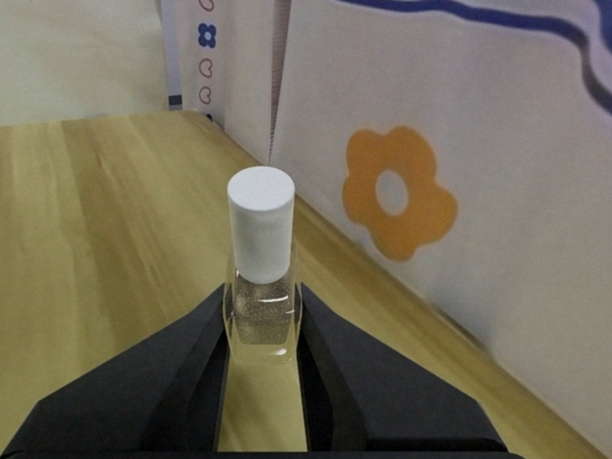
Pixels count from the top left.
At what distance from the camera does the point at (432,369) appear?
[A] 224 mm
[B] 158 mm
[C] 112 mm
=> A
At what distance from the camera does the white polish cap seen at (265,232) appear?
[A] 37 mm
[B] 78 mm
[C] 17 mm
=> B
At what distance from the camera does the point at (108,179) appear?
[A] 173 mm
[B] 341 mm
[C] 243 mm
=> B
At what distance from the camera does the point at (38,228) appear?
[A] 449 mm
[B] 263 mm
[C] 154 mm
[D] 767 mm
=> B
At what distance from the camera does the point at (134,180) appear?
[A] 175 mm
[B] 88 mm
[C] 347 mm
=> C
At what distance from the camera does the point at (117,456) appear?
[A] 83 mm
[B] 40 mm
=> B
